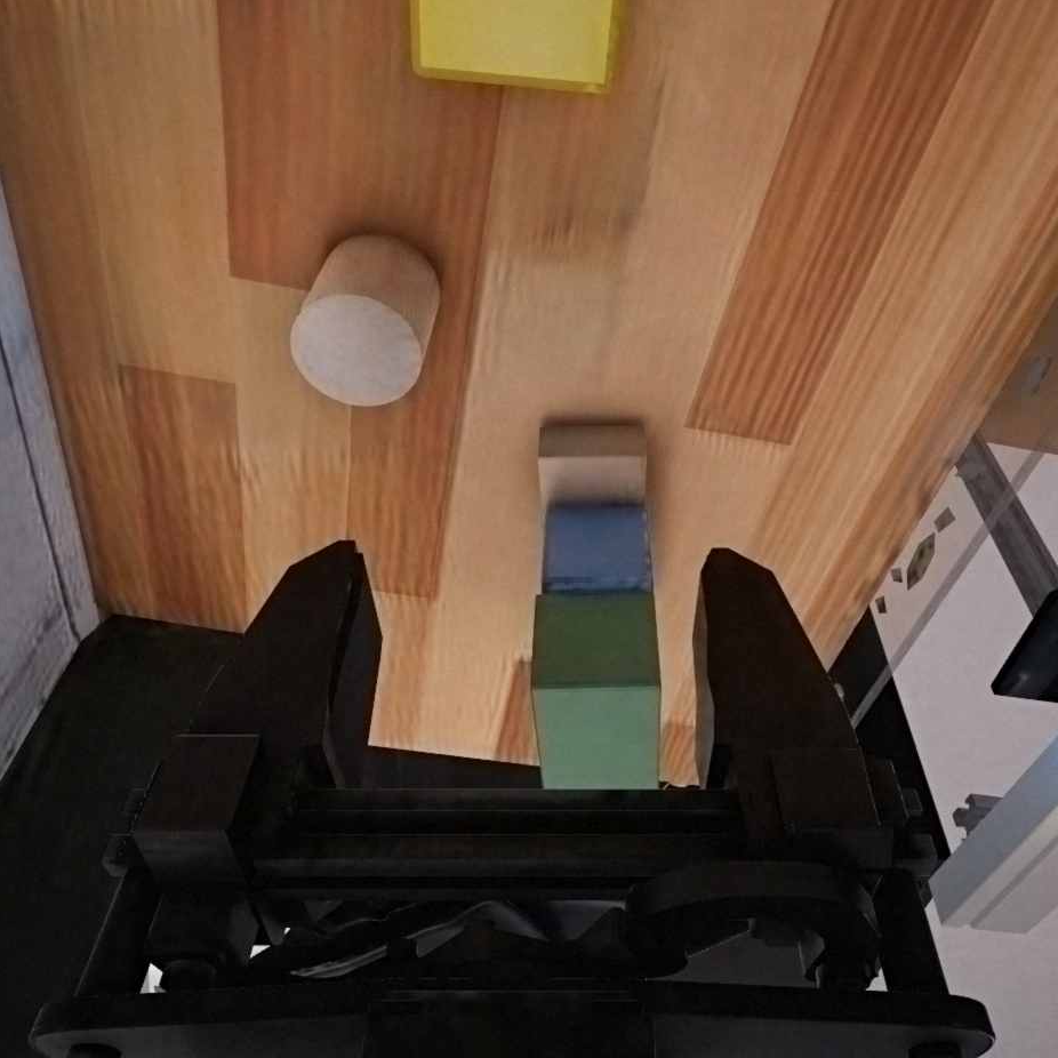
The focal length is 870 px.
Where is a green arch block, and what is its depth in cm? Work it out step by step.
Location: (614, 665)
Edges: (530, 690), (661, 690)
Size in pixels = 661 − 530 = 131 px
Actual size ≈ 2.9 cm
Depth = focal length × actual size / size in pixels = 870 × 2.9 / 131 = 19.3 cm
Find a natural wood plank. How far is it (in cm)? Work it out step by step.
Location: (578, 478)
Edges: (539, 482), (645, 478)
Size in pixels = √((645 − 539)² + (482 − 478)²) = 106 px
Actual size ≈ 2.8 cm
Depth = focal length × actual size / size in pixels = 870 × 2.8 / 106 = 23.0 cm
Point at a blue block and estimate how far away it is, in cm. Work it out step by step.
Location: (575, 551)
Edges: (542, 550), (650, 550)
Size in pixels = 650 − 542 = 108 px
Actual size ≈ 2.8 cm
Depth = focal length × actual size / size in pixels = 870 × 2.8 / 108 = 22.6 cm
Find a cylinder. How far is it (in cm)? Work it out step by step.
Location: (367, 334)
Edges: (331, 397), (408, 244)
Size in pixels = √((408 − 331)² + (397 − 244)²) = 171 px
Actual size ≈ 4.0 cm
Depth = focal length × actual size / size in pixels = 870 × 4.0 / 171 = 20.4 cm
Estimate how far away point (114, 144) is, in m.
0.192
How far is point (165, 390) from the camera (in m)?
0.233
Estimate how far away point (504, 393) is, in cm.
23.3
